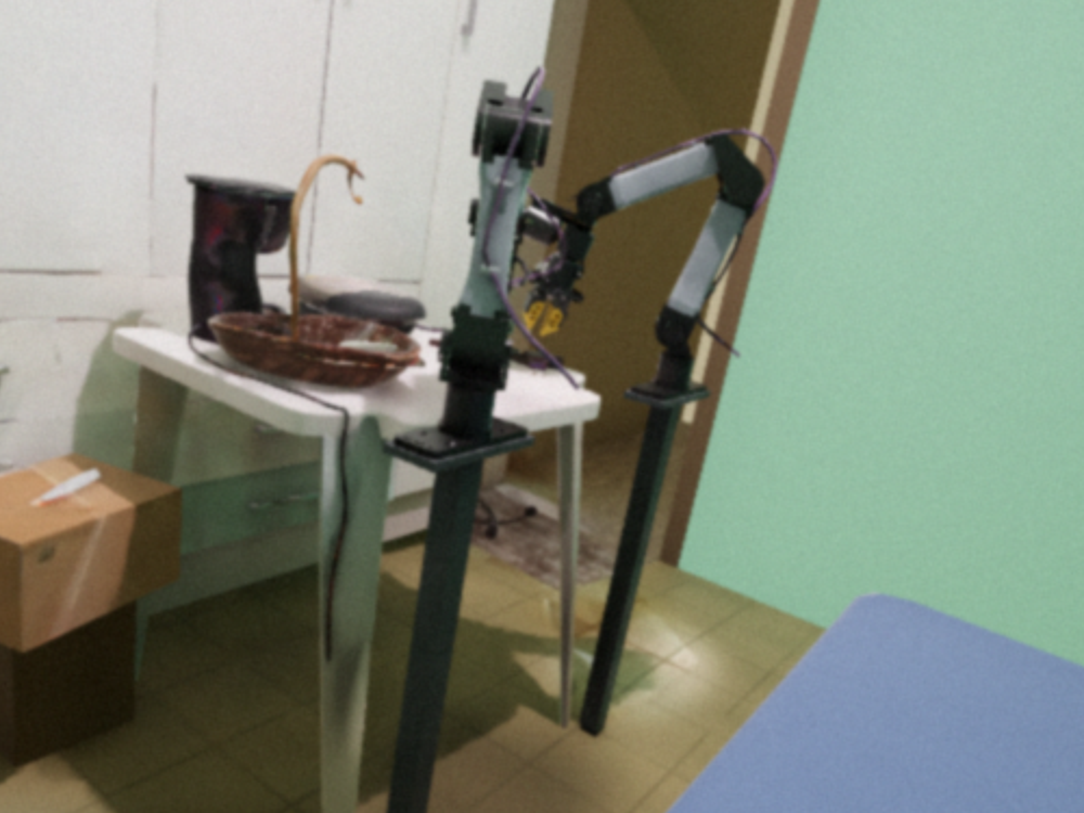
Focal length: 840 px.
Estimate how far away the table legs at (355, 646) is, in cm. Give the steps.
Real size: about 57.0 cm
Edges: (355, 427), (355, 799)
Size in pixels = 799 - 427 = 372 px
Depth = focal length * real size / size in pixels = 840 * 57.0 / 372 = 128.7 cm
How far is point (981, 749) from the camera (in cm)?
97.3
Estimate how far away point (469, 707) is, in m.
1.781
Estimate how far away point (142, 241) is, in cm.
152.4
